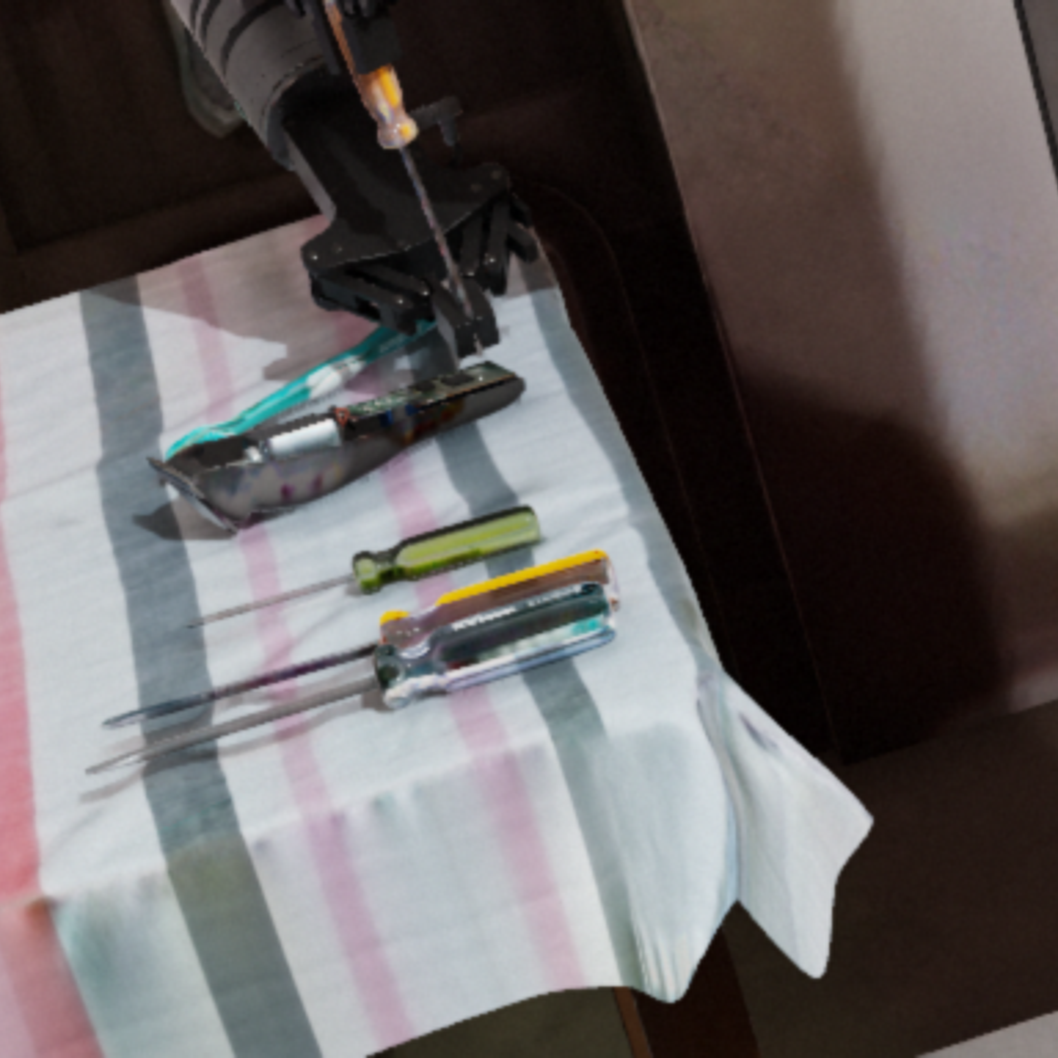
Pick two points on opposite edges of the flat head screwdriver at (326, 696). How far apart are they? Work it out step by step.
Real size: about 18.4 cm
Opposite edges: (85, 772), (611, 608)
Size in pixels = sqrt((611 - 85)^2 + (772 - 608)^2) = 551 px
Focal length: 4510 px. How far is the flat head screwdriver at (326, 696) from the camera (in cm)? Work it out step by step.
Depth = focal length * real size / size in pixels = 4510 * 18.4 / 551 = 150.6 cm
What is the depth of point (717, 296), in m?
2.789
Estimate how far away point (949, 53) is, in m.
2.755
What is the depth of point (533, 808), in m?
1.463
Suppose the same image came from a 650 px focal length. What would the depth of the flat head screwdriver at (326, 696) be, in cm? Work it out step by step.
Depth = focal length * real size / size in pixels = 650 * 18.4 / 551 = 21.7 cm
